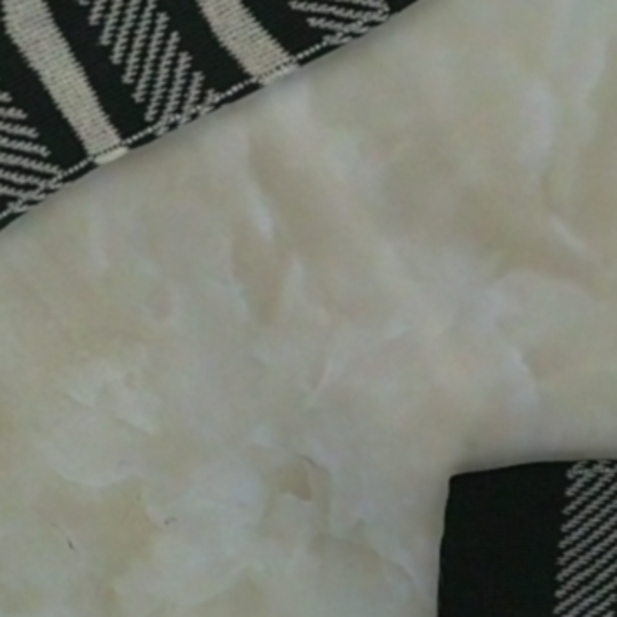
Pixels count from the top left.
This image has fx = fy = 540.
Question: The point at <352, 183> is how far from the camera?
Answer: about 5.8 inches

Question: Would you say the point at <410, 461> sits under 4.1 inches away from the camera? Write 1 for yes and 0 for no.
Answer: 0

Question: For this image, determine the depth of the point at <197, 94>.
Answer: about 5.6 inches

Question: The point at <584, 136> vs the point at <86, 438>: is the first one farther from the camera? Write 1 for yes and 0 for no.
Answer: 0

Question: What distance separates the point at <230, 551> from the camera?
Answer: about 7.0 inches

